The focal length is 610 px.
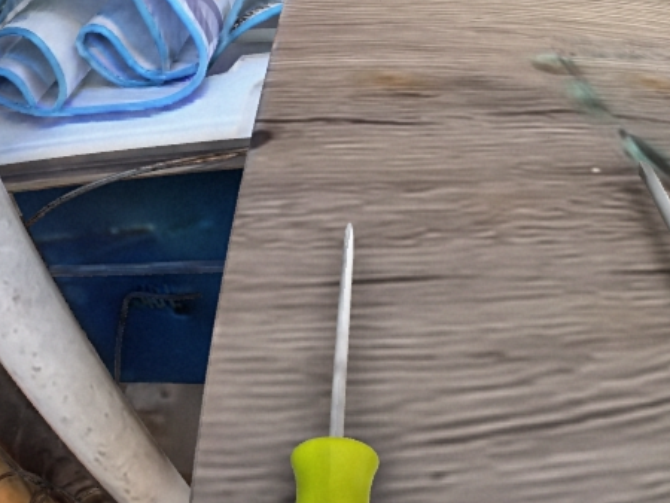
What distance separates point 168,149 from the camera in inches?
18.45

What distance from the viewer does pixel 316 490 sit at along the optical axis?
111 mm

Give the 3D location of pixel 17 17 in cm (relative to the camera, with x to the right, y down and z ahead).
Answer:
(-28.2, -19.9, 45.8)

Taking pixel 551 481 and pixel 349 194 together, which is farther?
pixel 349 194

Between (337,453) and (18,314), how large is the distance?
353 millimetres

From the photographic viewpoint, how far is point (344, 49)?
0.267 metres

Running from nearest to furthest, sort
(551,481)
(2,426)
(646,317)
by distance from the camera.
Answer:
(551,481)
(646,317)
(2,426)

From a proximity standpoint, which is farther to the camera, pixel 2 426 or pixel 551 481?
pixel 2 426

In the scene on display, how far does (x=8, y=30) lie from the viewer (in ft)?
1.427

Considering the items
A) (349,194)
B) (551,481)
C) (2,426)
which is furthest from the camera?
(2,426)

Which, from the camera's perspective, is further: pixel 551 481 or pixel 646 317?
pixel 646 317

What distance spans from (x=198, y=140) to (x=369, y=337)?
333mm

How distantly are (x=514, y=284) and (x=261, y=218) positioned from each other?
0.261 ft

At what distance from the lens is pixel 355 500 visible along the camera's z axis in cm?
11.0

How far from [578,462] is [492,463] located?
0.020 m

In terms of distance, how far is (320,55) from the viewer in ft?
0.867

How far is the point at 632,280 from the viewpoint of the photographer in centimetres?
16.2

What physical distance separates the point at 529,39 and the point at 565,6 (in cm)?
5.4

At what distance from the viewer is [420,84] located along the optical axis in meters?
0.243

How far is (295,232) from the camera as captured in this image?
0.606 feet

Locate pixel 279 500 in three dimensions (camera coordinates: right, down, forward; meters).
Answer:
(-0.013, 0.054, 0.126)

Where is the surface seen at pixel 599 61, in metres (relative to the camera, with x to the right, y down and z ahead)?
(0.121, -0.088, 0.254)

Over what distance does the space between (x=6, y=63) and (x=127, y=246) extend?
0.244 metres
